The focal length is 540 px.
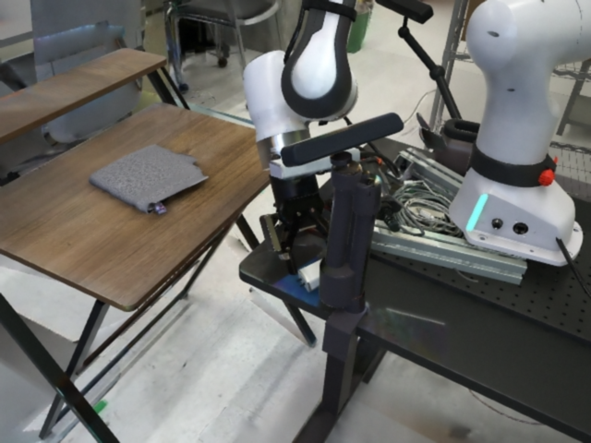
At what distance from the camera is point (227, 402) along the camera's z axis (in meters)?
1.530

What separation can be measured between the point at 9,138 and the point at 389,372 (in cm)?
119.8

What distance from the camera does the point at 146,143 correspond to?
49.89 inches

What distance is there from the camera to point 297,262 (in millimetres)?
945

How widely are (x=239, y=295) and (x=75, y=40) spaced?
1.017m

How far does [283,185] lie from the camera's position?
0.851 m

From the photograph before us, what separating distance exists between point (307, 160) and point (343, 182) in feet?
0.230

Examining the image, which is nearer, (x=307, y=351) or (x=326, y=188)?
(x=326, y=188)

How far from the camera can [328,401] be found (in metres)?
1.450

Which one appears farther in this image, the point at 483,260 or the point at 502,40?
the point at 483,260

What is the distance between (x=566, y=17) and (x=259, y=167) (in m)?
0.674

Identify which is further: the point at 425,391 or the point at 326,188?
the point at 425,391

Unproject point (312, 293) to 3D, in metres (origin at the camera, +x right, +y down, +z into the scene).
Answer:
(0.028, 0.117, 0.889)

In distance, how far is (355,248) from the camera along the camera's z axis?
78.4 cm

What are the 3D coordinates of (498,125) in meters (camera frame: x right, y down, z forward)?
(0.309, -0.147, 0.826)

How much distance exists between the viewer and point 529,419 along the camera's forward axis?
1.532 meters

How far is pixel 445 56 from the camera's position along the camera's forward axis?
6.947ft
